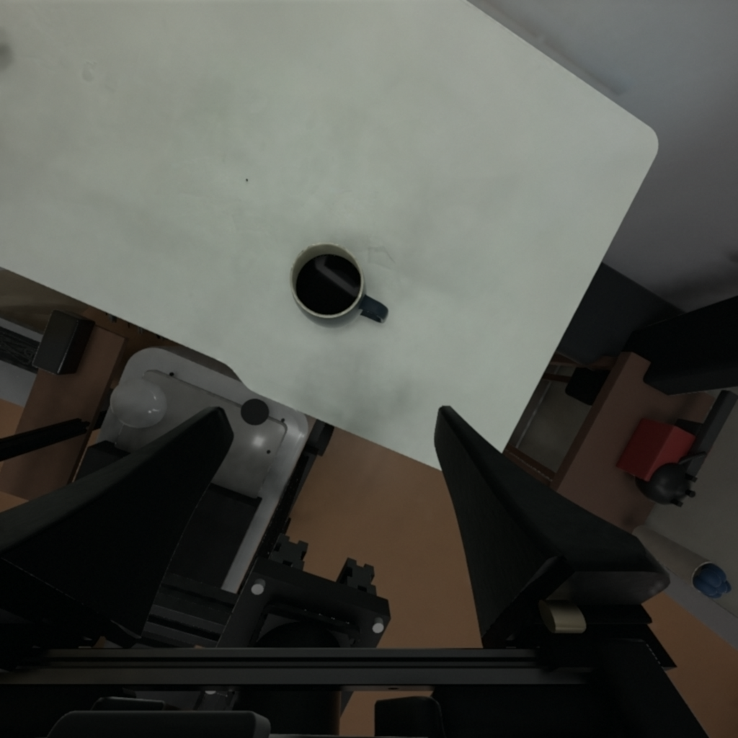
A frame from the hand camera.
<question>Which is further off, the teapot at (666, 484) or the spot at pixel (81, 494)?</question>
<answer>the teapot at (666, 484)</answer>
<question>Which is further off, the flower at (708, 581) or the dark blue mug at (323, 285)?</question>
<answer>the flower</answer>
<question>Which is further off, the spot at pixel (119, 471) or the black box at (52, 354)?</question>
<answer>the black box at (52, 354)</answer>
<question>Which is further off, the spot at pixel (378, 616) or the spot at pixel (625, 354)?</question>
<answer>the spot at pixel (625, 354)</answer>
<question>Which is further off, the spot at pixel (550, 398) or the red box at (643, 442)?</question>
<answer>the spot at pixel (550, 398)</answer>
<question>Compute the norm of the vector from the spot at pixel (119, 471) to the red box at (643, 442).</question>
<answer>89.7 cm</answer>
